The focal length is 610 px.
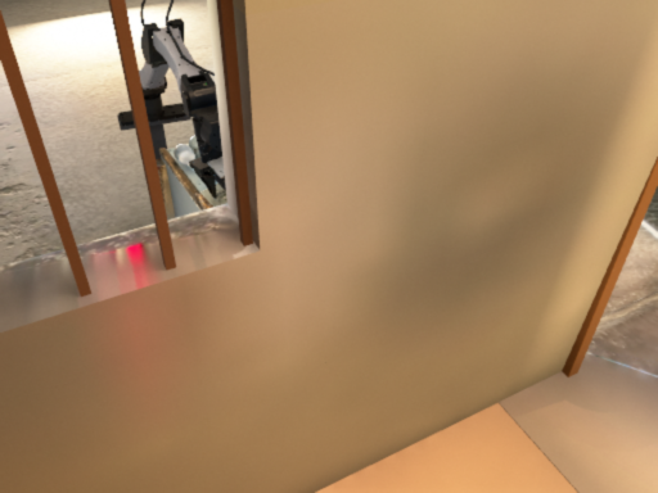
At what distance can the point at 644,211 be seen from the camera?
1.558m

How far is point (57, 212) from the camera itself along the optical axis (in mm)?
824

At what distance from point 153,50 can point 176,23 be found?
9.2 cm

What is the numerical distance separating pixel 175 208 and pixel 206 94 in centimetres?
51.0

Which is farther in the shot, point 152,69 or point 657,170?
point 152,69

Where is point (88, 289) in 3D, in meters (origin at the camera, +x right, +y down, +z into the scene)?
(-0.360, 0.064, 0.919)

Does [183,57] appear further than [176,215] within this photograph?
No

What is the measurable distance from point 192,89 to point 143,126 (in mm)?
590

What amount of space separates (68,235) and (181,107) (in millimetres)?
1135

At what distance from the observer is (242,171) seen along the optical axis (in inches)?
36.56

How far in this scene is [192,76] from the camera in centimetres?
138.9

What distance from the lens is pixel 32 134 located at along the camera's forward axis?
0.749 m

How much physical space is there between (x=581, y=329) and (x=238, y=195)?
1.301 m

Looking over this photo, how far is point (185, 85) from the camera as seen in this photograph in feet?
4.490

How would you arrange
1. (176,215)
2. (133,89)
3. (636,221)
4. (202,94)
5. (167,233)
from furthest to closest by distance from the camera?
(176,215) → (636,221) → (202,94) → (167,233) → (133,89)

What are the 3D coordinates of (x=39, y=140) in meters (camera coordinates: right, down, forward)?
(-0.357, -0.131, 0.757)

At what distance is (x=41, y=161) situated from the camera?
773 millimetres

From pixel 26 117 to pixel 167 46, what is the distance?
76.7 cm

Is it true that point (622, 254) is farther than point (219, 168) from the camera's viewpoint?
Yes

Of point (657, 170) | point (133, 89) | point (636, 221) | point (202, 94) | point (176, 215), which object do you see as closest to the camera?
point (133, 89)

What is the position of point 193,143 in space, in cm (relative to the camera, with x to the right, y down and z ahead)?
(-37.3, -28.5, 169.0)

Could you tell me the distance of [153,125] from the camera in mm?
1855

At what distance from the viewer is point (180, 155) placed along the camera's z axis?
5.367 ft
